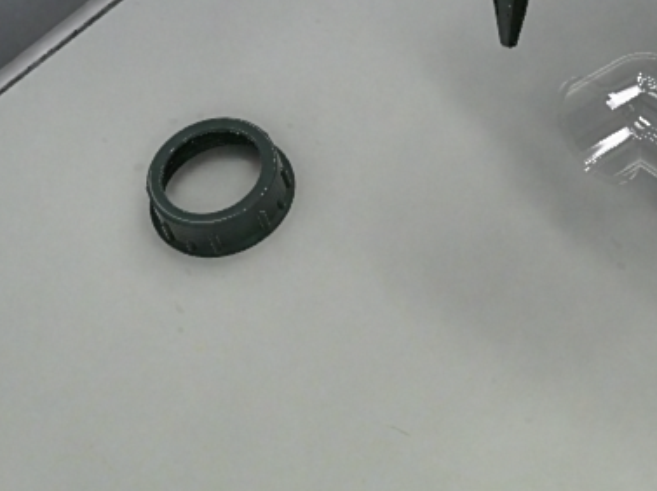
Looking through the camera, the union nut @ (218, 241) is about 35.4 inches away.
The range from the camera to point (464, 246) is 34.6 inches.
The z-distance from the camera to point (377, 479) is 32.3 inches.
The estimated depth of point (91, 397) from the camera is 34.5 inches.
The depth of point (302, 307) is 34.6 inches.
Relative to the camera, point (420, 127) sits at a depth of 36.3 inches.
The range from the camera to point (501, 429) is 32.4 inches.
